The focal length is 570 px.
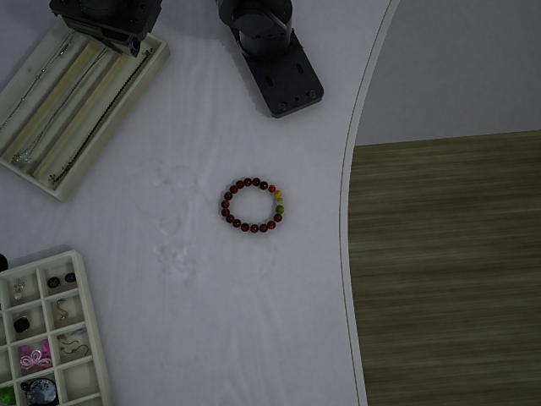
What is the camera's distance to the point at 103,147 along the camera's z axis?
2.213 feet

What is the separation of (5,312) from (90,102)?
0.256 m

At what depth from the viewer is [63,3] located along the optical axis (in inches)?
22.69

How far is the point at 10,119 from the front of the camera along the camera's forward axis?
684 millimetres

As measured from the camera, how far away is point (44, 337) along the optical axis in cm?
60.2

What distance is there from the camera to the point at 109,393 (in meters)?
0.586

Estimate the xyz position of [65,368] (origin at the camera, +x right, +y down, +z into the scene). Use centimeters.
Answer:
(-21.7, 17.5, 59.8)

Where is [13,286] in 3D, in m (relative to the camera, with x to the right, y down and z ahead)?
(-0.285, 0.092, 0.626)

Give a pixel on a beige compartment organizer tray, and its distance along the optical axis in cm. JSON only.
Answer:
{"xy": [84, 381], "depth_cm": 59.7}

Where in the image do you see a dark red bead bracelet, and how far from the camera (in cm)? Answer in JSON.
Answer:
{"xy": [255, 227], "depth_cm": 63.7}

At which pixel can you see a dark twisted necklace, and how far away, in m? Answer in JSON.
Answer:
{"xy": [69, 164], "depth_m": 0.663}

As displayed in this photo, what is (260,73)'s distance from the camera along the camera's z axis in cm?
67.8

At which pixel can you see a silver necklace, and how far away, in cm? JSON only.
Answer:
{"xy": [38, 77], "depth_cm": 69.6}

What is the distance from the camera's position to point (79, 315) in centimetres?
61.7

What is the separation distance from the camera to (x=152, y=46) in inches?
27.91

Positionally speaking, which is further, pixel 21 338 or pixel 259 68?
pixel 259 68

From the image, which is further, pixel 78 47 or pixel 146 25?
pixel 78 47

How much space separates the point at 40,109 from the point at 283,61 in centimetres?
29.4

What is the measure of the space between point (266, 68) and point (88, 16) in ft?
0.692

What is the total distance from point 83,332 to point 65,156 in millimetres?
208

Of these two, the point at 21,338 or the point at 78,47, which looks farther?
the point at 78,47

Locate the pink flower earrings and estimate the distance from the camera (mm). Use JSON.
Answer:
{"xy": [30, 364], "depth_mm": 589}

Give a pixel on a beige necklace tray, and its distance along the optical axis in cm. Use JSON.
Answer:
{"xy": [13, 137], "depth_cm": 67.7}
